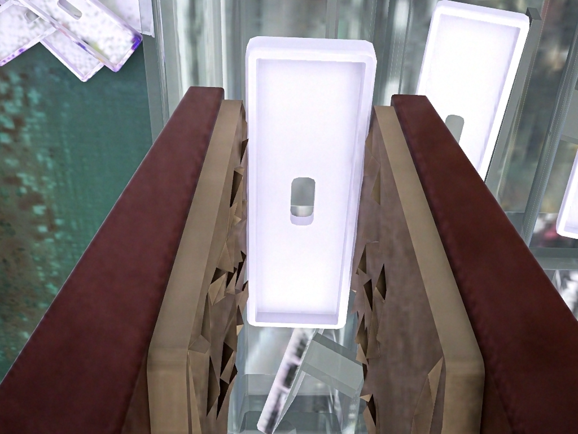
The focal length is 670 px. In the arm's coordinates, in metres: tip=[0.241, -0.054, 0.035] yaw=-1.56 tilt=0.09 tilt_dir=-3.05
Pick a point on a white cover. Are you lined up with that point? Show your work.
White cover: pixel (466, 78)
Where the gripper would land: (301, 96)
Gap right in the picture: about 0.022 m
Gap up in the picture: about 0.004 m
Picture right, in the arm's axes = (cos(yaw), sin(yaw)) = (cos(-1.56), sin(-1.56)) = (0.011, -1.000)
Picture up, in the arm's axes = (-sin(yaw), cos(yaw)) = (1.000, 0.011)
Move = gap right * picture right + gap up * picture up = 0.022 * (0.011, -1.000) + 0.004 * (1.000, 0.011) = (0.004, -0.022) m
Target = tip + move = (0.241, -0.054) + (0.004, -0.022) = (0.245, -0.076) m
Length of the move = sqrt(0.004^2 + (-0.022)^2) = 0.022 m
Lined up (within 0.02 m)? 0.022 >= 0.02, so no
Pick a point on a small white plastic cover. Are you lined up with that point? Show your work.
Small white plastic cover: pixel (113, 38)
Where the gripper would land: (301, 96)
Gap right in the picture: about -0.046 m
Gap up in the picture: about -0.023 m, after correcting for the viewing angle (in raw pixels, the point is above the landing spot)
Picture right, in the arm's axes = (cos(yaw), sin(yaw)) = (cos(-1.56), sin(-1.56)) = (0.011, -1.000)
Picture up, in the arm's axes = (-sin(yaw), cos(yaw)) = (1.000, 0.011)
Move = gap right * picture right + gap up * picture up = -0.046 * (0.011, -1.000) + (-0.023) * (1.000, 0.011) = (-0.024, 0.046) m
Target = tip + move = (0.241, -0.054) + (-0.024, 0.046) = (0.217, -0.008) m
Length of the move = sqrt((-0.024)^2 + 0.046^2) = 0.052 m
Lined up (within 0.02 m)? 0.052 >= 0.02, so no
